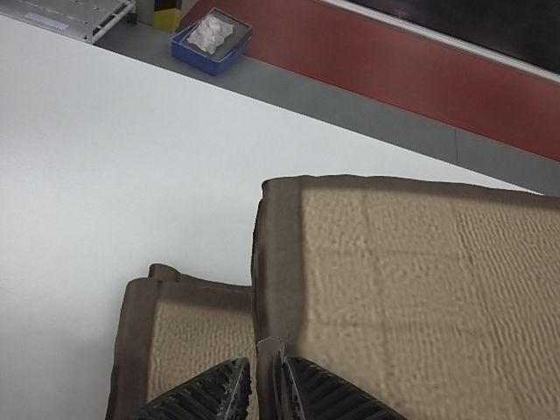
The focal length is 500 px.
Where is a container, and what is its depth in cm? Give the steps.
Location: (222, 41)
Edge pixels: (186, 28), (241, 55)
Size in the image = √((241 − 186)² + (55 − 28)²) = 61 px
True size ≈ 23.6 cm
Depth = focal length × true size ÷ size in the image = 500 × 23.6 ÷ 61 = 193.4 cm
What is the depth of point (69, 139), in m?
0.349
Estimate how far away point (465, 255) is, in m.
0.178
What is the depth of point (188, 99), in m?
0.415
